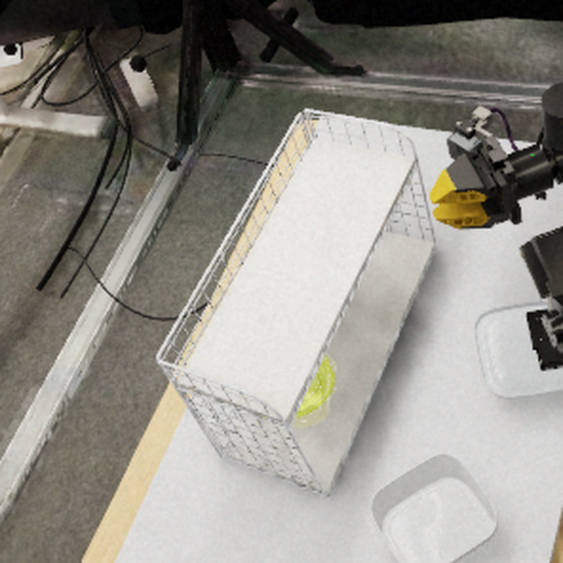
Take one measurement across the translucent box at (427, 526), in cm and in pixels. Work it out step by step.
Real span ≈ 13.4 cm
Endpoints: (390, 551), (484, 490)
Span in pixels = √((484 − 390)² + (551 − 490)²) = 112 px
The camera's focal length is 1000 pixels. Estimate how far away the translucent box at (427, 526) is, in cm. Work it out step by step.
Depth = focal length × real span ÷ span in pixels = 1000 × 13.4 ÷ 112 = 119.6 cm
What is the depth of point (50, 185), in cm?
266.2
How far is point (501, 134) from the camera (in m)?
2.355
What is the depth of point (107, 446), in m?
2.091
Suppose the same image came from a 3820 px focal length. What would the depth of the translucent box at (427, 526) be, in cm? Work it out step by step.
Depth = focal length × real span ÷ span in pixels = 3820 × 13.4 ÷ 112 = 457.0 cm
